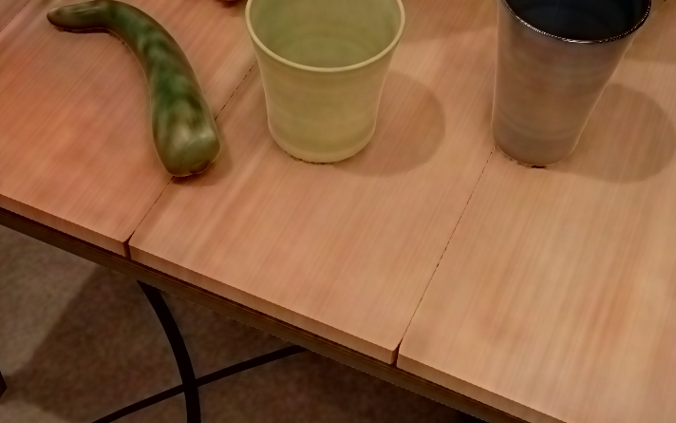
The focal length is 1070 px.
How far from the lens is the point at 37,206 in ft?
1.825

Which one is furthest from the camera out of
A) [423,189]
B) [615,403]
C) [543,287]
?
[423,189]

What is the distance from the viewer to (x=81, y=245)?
0.682 m

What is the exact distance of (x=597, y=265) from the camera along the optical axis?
547mm

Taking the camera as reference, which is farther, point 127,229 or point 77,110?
point 77,110

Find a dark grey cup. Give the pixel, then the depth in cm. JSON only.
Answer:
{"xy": [601, 9], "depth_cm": 55.0}

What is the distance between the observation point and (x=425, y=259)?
0.545 meters

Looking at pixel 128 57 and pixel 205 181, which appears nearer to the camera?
pixel 205 181

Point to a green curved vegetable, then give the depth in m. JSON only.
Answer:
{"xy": [178, 106], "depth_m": 0.556}

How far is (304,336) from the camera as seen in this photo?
2.128 feet

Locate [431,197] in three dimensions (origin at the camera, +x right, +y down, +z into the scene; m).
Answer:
(0.050, -0.008, 0.570)

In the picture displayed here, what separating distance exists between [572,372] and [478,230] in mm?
91

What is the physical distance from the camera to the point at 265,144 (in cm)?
58.8

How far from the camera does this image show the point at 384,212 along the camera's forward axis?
0.562 meters

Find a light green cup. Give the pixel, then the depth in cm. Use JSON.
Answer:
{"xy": [314, 112], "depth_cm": 54.1}

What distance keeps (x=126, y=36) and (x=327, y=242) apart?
0.580 ft

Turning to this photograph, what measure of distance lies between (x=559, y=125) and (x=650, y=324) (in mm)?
110

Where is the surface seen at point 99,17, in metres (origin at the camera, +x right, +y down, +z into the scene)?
(-0.140, -0.114, 0.627)

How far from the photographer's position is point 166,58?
58.6 cm

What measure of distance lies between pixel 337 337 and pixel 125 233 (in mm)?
121
